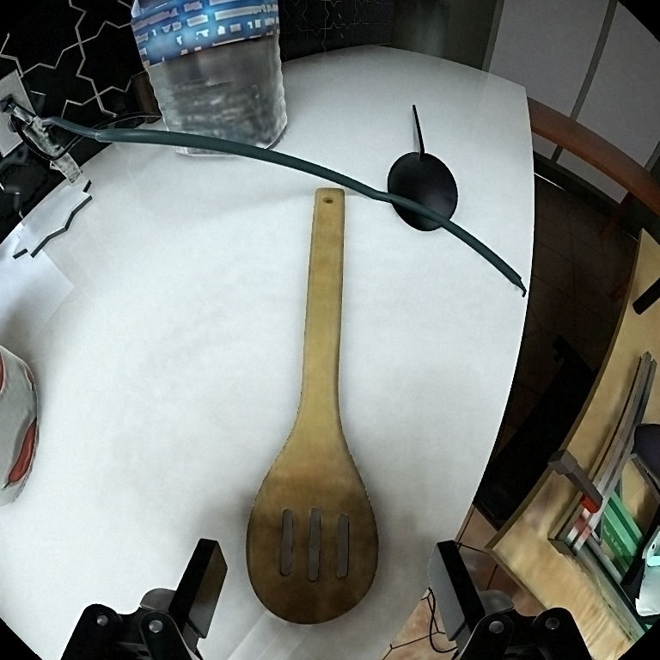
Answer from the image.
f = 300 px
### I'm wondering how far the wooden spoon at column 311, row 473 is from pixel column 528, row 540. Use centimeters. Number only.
37.2

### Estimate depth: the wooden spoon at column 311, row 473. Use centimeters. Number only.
13.2

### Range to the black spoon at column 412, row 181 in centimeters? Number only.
25.3

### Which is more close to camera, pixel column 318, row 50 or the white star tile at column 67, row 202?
white star tile at column 67, row 202

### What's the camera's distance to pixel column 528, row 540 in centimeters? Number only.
27.0

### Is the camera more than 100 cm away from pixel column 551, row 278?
yes

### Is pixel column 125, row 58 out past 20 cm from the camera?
yes

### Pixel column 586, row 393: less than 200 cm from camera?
yes

